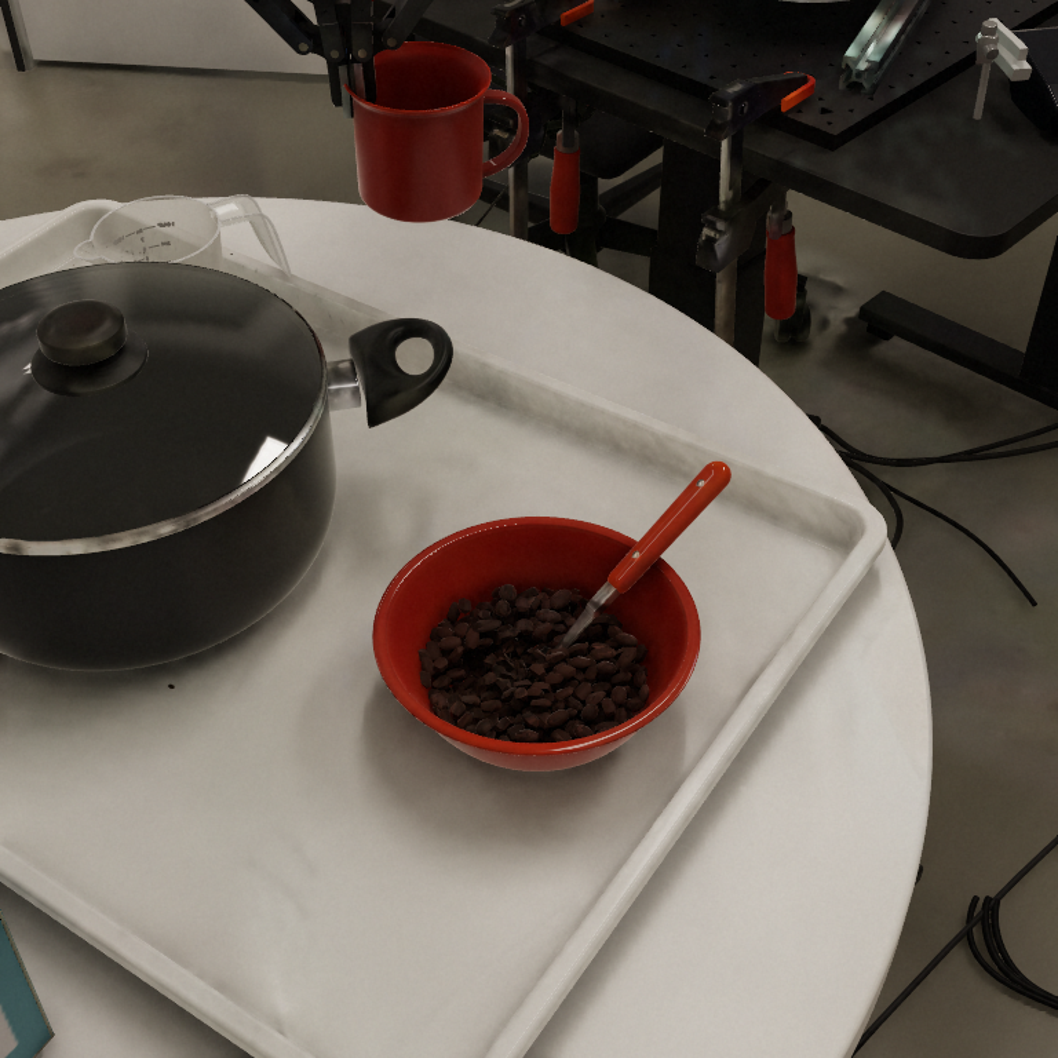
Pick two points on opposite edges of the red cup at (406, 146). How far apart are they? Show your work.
Real size ≈ 11.1 cm
Edge pixels: (359, 192), (488, 68)
Size in the image = sqrt((488 - 359)^2 + (192 - 68)^2) = 179 px
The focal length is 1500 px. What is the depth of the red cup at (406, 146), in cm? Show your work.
Depth = focal length * real size / size in the image = 1500 * 11.1 / 179 = 93.0 cm
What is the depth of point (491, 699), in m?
0.770
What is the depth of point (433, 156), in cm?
91.4
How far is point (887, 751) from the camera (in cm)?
76.8
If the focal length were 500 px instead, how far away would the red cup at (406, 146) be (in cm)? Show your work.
Depth = focal length * real size / size in the image = 500 * 11.1 / 179 = 31.0 cm
